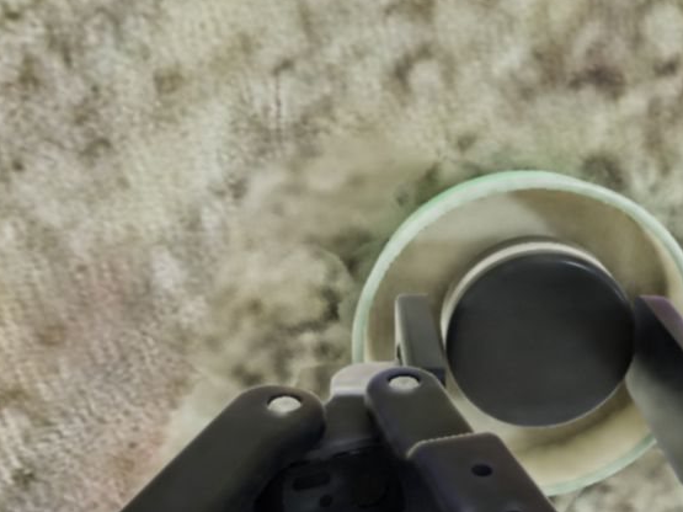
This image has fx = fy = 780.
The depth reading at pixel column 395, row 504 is 0.120 m.
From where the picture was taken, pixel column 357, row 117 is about 0.163 m away.
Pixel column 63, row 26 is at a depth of 0.160 m.
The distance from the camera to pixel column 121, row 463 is 0.194 m.
